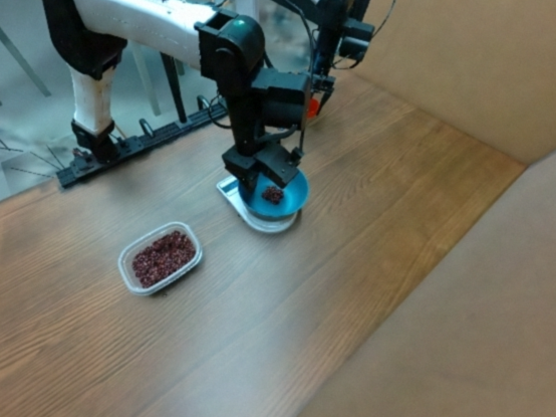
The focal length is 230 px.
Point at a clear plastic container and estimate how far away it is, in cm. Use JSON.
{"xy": [141, 243], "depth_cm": 50.5}
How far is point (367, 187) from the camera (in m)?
0.68
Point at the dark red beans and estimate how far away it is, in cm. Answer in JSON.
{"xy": [160, 246], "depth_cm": 51.9}
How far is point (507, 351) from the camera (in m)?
0.21
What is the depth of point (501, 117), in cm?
72.1
